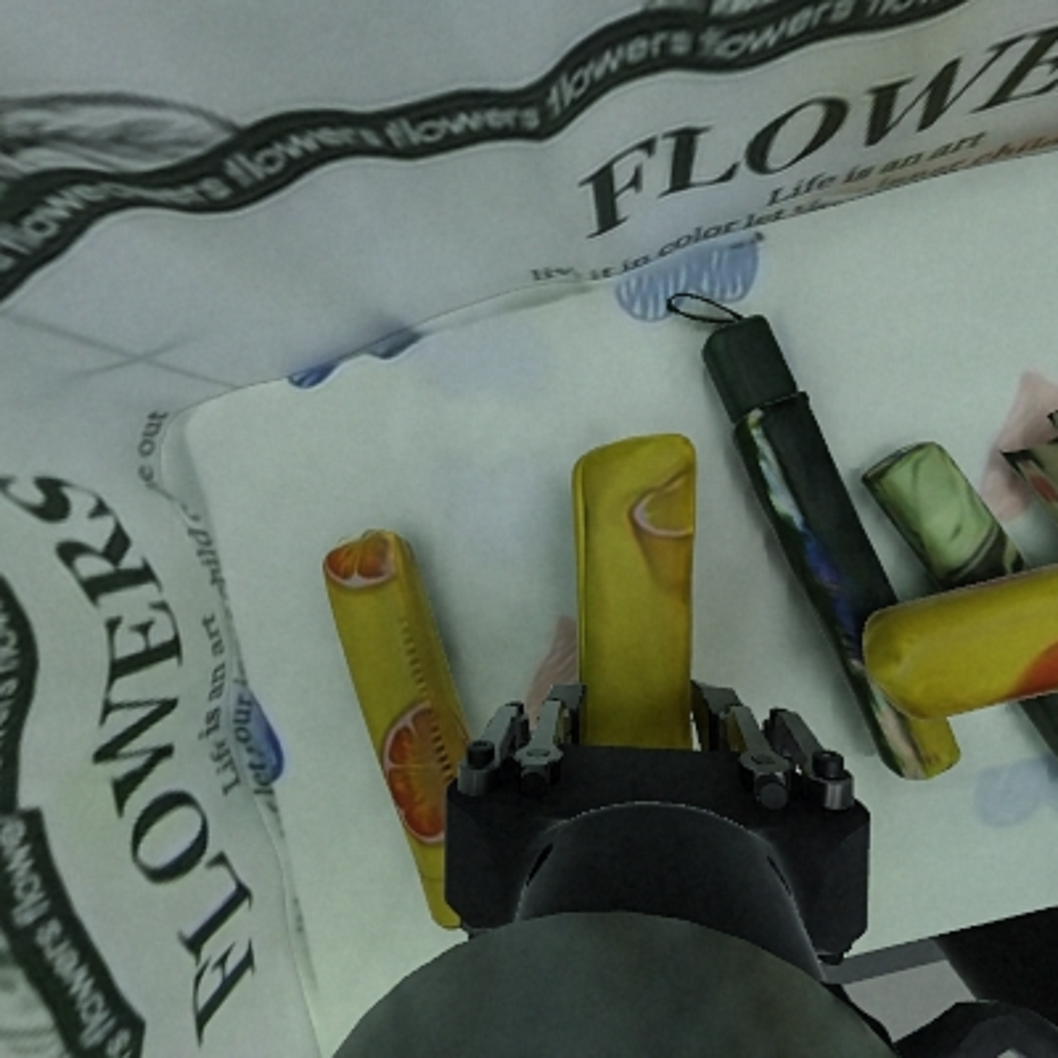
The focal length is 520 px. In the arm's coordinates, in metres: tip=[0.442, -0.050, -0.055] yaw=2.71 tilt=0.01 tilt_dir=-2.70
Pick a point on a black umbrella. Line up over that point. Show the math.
Black umbrella: at (744, 371)
Going straight down, the gripper lands at: (639, 678)
Gap right in the picture ≈ 0.055 m
Gap up in the picture ≈ 0.151 m
Picture right, in the arm's axes = (cos(yaw), sin(yaw)) = (cos(2.71), sin(2.71)) = (-0.908, 0.418)
Picture up, in the arm's axes = (-sin(yaw), cos(yaw)) = (-0.418, -0.908)
Move = gap right · picture right + gap up · picture up = 0.055 · (-0.908, 0.418) + 0.151 · (-0.418, -0.908) = (-0.113, -0.114) m
Goal = tip + move = (0.442, -0.050) + (-0.113, -0.114) = (0.329, -0.164) m
Length of the move = √((-0.113)² + (-0.114)²) = 0.161 m
Lined up before the move (within 0.02 m)? 0.161 ≥ 0.02, so no
